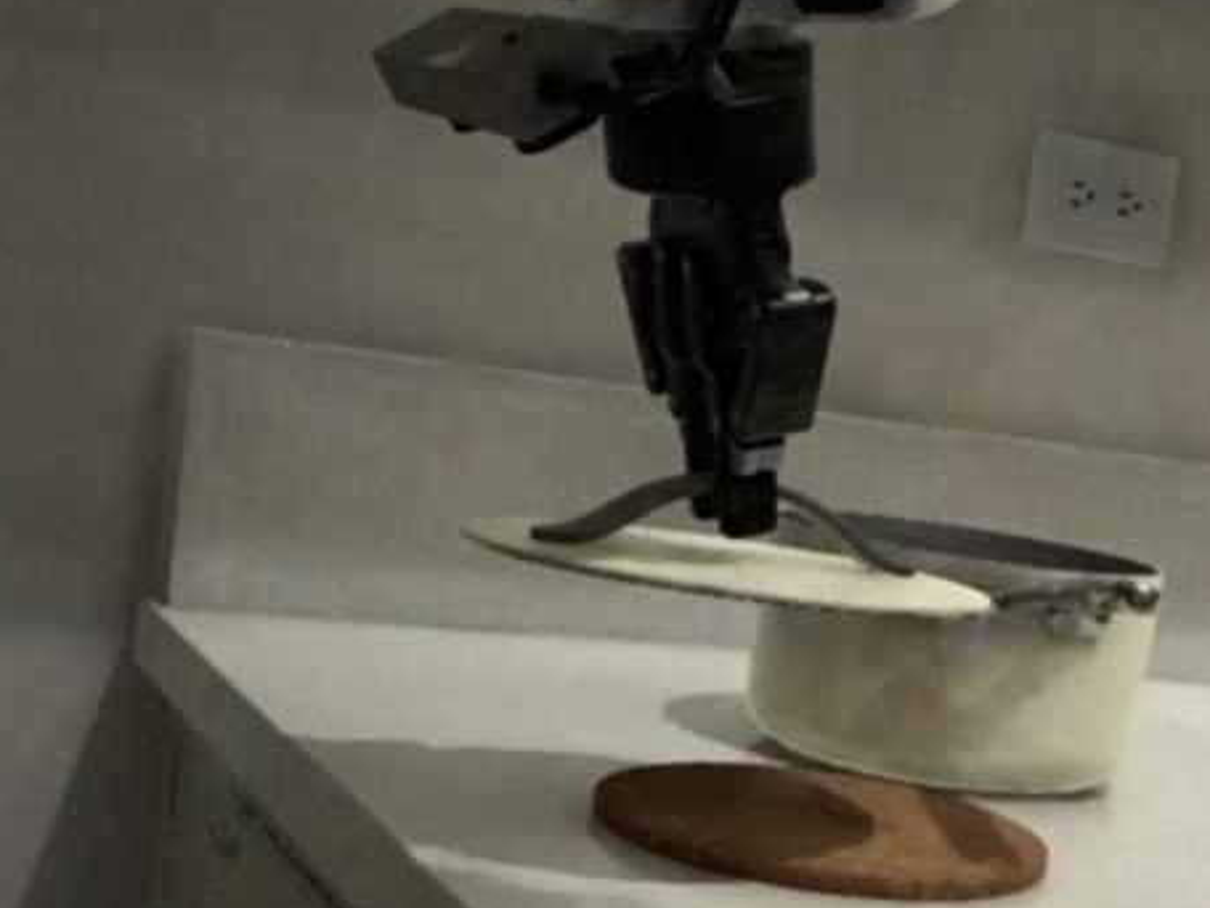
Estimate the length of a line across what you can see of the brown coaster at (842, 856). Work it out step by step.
Physical span ~ 17.7 cm
Edges: (594, 797), (1047, 867)
Span in pixels = sqrt((1047 - 594)**2 + (867 - 797)**2) = 458 px
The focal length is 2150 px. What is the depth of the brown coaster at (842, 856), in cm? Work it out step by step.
Distance from the camera = focal length * physical span / span in pixels = 2150 * 17.7 / 458 = 83.1 cm
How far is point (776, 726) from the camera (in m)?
1.017
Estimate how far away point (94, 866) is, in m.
1.226
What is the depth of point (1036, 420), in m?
1.461
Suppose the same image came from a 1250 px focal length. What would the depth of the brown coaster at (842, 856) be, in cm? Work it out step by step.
Distance from the camera = focal length * physical span / span in pixels = 1250 * 17.7 / 458 = 48.3 cm
